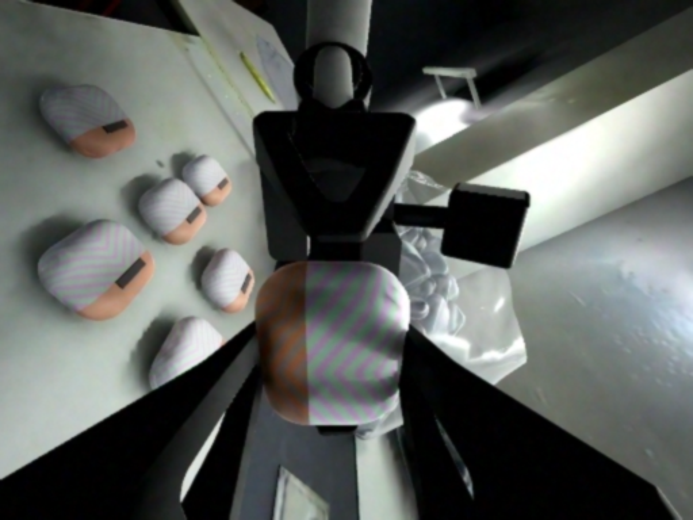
Input: I'd like the distance from the camera to the spot at pixel (226, 371). Measure in m.
Output: 0.078
Input: Judging by depth only, is the small rounded block near (210, 182) nearer to the viewer than the spot at pixel (37, 280)?
Output: No
Input: Which is at a greater distance from the camera, the spot at pixel (190, 213) or the spot at pixel (638, 434)?
Output: spot at pixel (638, 434)
Input: Determine the distance from the small rounded block near (210, 182) to the spot at pixel (566, 331). Measure in m.
Output: 0.769
Input: Tell me if the spot at pixel (251, 431) is nearer to the camera than 0.06 metres.
Output: No
Input: Is the spot at pixel (566, 331) nearer to the camera than the spot at pixel (536, 188), or the other way round?
Output: spot at pixel (566, 331)
